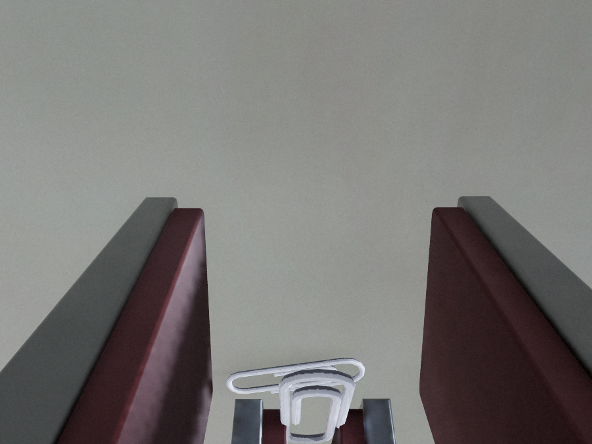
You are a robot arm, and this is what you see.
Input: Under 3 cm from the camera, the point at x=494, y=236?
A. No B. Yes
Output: A
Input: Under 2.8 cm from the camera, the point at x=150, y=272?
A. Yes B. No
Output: B
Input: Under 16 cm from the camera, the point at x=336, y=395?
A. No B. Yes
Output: B
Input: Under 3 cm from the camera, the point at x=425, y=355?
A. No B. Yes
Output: A
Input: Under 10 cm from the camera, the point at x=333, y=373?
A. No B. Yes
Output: B
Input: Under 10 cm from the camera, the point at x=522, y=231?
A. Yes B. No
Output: A
